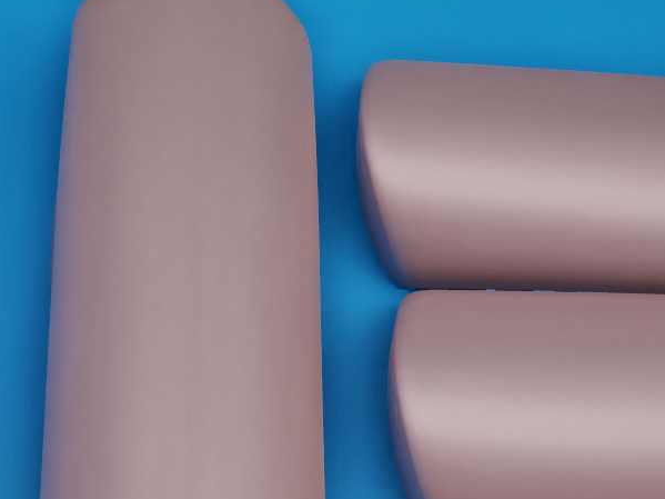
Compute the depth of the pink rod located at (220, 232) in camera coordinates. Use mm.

about 160 millimetres

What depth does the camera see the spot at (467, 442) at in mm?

about 168 millimetres

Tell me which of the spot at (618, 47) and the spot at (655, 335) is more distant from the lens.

the spot at (618, 47)

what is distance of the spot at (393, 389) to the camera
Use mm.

about 171 millimetres

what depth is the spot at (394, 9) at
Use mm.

about 207 millimetres

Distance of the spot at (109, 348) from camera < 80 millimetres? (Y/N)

N

